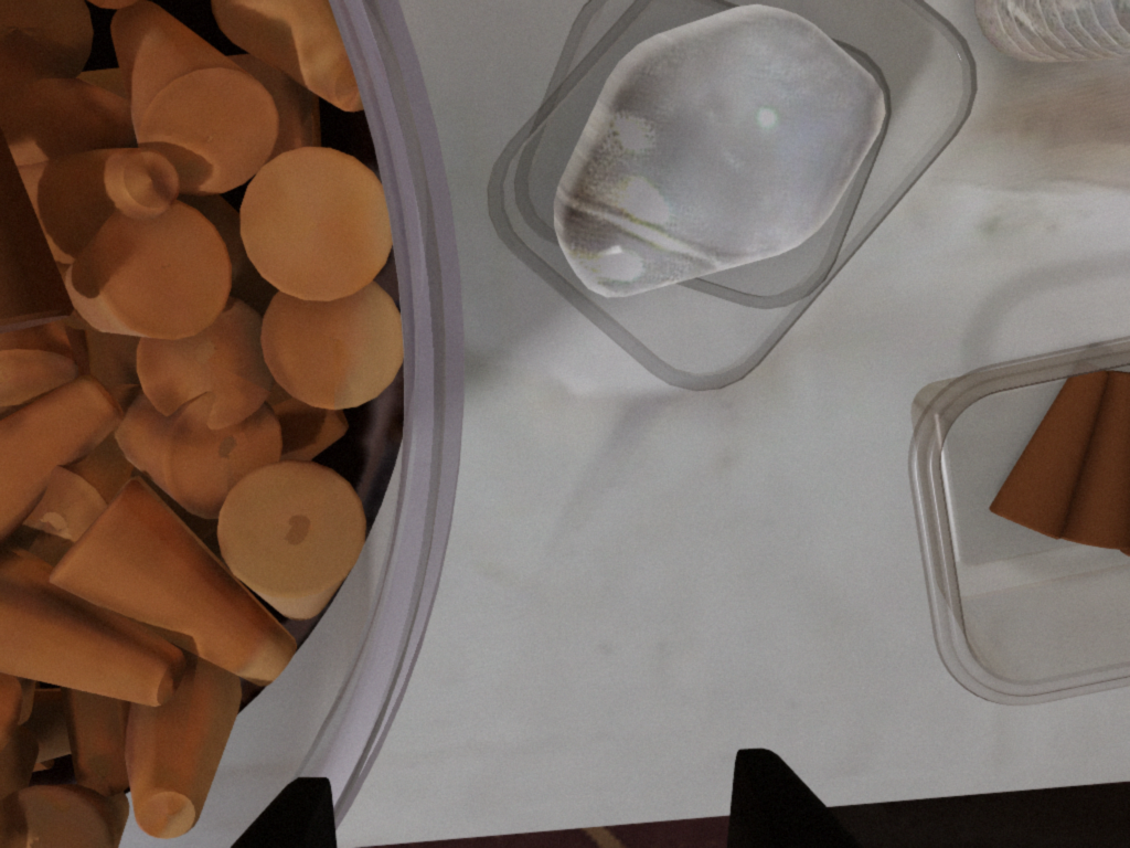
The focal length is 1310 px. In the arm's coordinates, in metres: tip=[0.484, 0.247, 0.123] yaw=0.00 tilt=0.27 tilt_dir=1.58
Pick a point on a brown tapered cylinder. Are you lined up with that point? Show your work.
Brown tapered cylinder: pixel (1033, 475)
Where the gripper would land: (538, 379)
Gap right in the picture ≈ 0.113 m
Gap up in the picture ≈ -0.018 m
Picture right, in the arm's axes = (cos(yaw), sin(yaw)) = (cos(0.00), sin(0.00)) = (1.000, 0.000)
Picture up, in the arm's axes = (-sin(yaw), cos(yaw)) = (0.000, 1.000)
Move = gap right * picture right + gap up * picture up = 0.113 * (1.000, 0.000) + (-0.018) * (0.000, 1.000) = (0.113, -0.018) m
Goal = tip + move = (0.484, 0.247) + (0.113, -0.018) = (0.597, 0.229) m
Length of the move = sqrt(0.113^2 + (-0.018)^2) = 0.114 m
Lined up (within 0.02 m)? 0.114 >= 0.02, so no
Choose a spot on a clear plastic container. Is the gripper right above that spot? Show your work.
Clear plastic container: pixel (828, 120)
Where the gripper would land: (538, 379)
Gap right in the picture ≈ 0.056 m
Gap up in the picture ≈ 0.059 m
Picture right, in the arm's axes = (cos(yaw), sin(yaw)) = (cos(0.00), sin(0.00)) = (1.000, 0.000)
Picture up, in the arm's axes = (-sin(yaw), cos(yaw)) = (0.000, 1.000)
Move = gap right * picture right + gap up * picture up = 0.056 * (1.000, 0.000) + 0.059 * (0.000, 1.000) = (0.056, 0.059) m
Goal = tip + move = (0.484, 0.247) + (0.056, 0.059) = (0.540, 0.306) m
Length of the move = sqrt(0.056^2 + 0.059^2) = 0.081 m
Lined up (within 0.02 m)? 0.081 >= 0.02, so no
